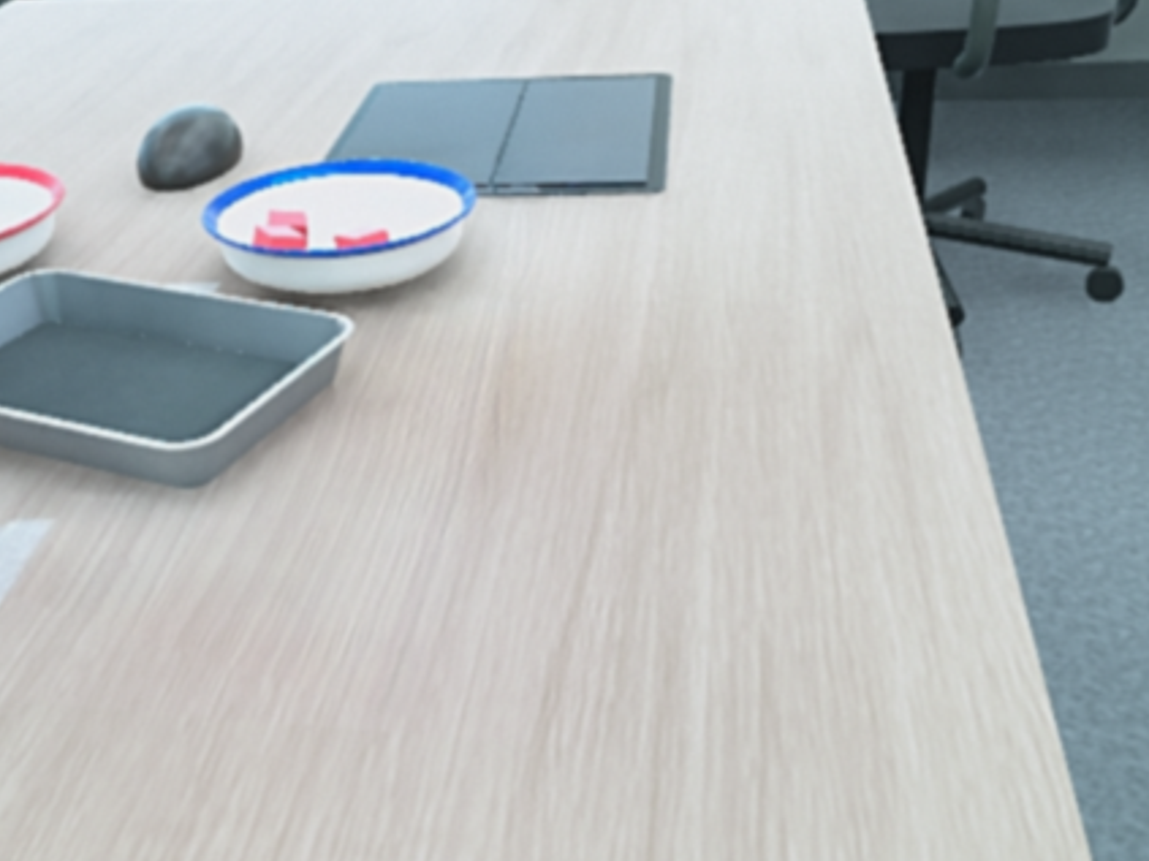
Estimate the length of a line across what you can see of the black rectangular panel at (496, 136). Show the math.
Real span ≈ 21.3 cm
Opposite edges: (337, 139), (667, 133)
Span in the image = √((667 − 337)² + (139 − 133)²) = 330 px
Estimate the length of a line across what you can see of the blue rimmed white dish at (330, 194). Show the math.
Real span ≈ 13.2 cm
Opposite edges: (204, 226), (461, 226)
Span in the image = 461 − 204 = 257 px
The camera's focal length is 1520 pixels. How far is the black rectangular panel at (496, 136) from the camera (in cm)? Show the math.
Depth = focal length × real span / span in the image = 1520 × 21.3 / 330 = 98.1 cm
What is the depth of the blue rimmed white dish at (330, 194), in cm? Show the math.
Depth = focal length × real span / span in the image = 1520 × 13.2 / 257 = 78.1 cm
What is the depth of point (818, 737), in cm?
44.7
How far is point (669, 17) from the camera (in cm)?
123.7
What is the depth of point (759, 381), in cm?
65.3
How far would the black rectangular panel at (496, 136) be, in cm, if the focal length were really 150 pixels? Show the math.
Depth = focal length × real span / span in the image = 150 × 21.3 / 330 = 9.7 cm
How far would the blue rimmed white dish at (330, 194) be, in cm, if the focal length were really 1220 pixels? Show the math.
Depth = focal length × real span / span in the image = 1220 × 13.2 / 257 = 62.7 cm
